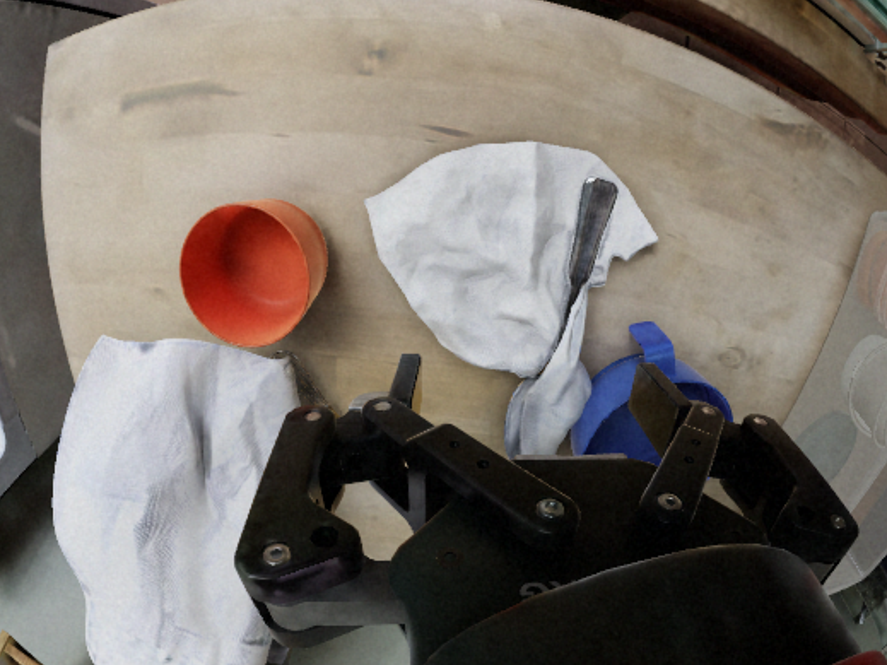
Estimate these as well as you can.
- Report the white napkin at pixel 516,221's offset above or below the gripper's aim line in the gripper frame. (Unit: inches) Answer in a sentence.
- The gripper's vertical error to the white napkin at pixel 516,221, expressed in its own frame, is 2.1 in up.
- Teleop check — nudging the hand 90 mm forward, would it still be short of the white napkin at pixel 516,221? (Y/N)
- N.
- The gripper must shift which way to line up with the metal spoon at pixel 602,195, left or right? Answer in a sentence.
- Aligning the TCP with the metal spoon at pixel 602,195 requires a shift to the right.
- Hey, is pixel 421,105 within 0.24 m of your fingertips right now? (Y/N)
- Y.
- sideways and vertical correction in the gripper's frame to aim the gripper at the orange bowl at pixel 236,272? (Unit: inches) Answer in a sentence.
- In gripper coordinates, pointing the fingers straight at the orange bowl at pixel 236,272 calls for a shift of 6.3 in to the left and 1.1 in up.
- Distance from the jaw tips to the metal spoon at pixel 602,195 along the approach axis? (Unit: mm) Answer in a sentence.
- The approach depth from the fingertips to the metal spoon at pixel 602,195 is about 69 mm.
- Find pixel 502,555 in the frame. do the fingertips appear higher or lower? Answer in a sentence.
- In the frame, the fingertips appear higher than pixel 502,555.
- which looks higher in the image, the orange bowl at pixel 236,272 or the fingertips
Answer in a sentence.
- In the image, the orange bowl at pixel 236,272 appears higher than the fingertips.
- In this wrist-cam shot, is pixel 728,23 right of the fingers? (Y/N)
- Y.
